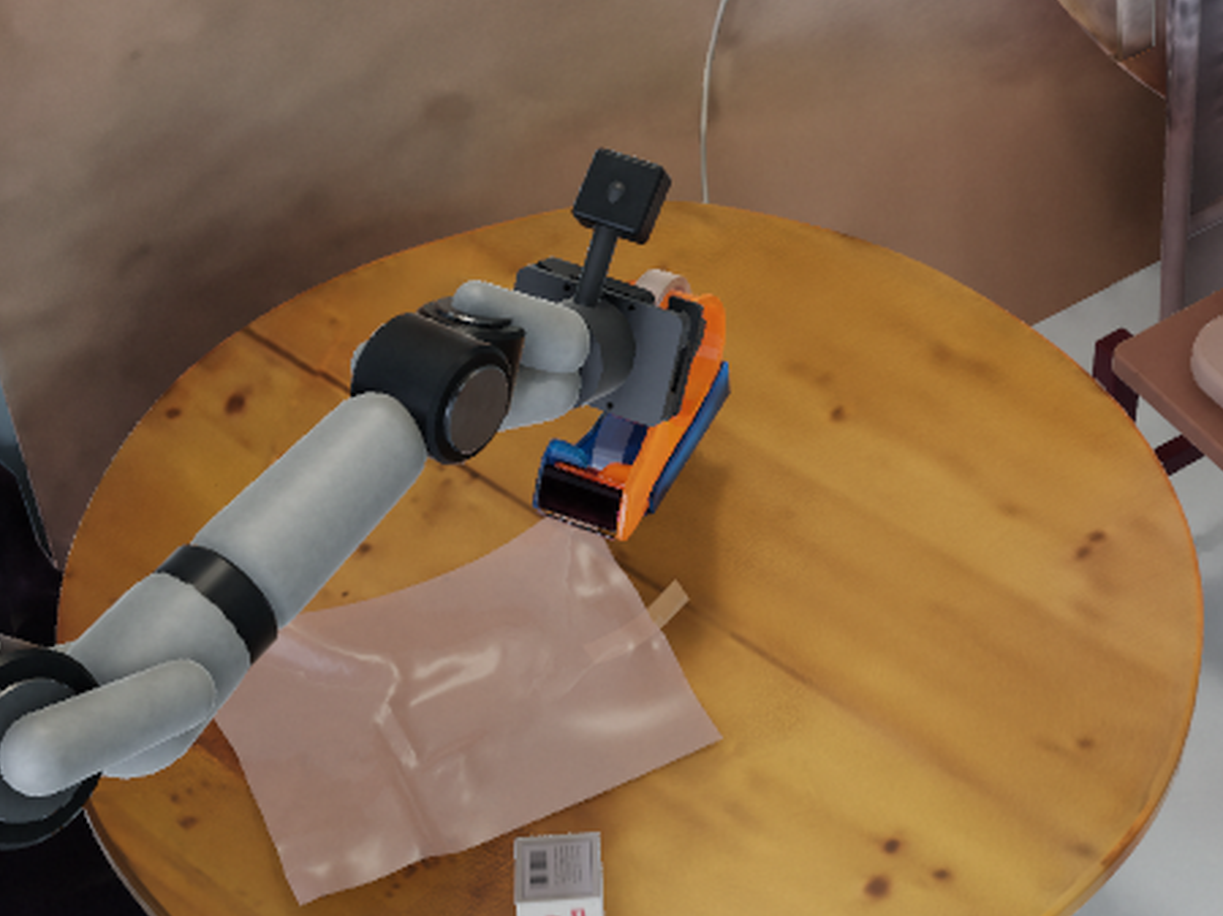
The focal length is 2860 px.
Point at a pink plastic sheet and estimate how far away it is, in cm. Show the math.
Location: (525, 640)
Opposite edges: (250, 787), (649, 619)
Size in pixels = √((649 − 250)² + (787 − 619)²) = 433 px
True size ≈ 24.3 cm
Depth = focal length × true size ÷ size in pixels = 2860 × 24.3 ÷ 433 = 160.5 cm
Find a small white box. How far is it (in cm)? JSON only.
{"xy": [561, 882], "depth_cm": 148.8}
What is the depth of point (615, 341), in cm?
154.5
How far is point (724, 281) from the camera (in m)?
1.882
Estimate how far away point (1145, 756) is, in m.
1.600
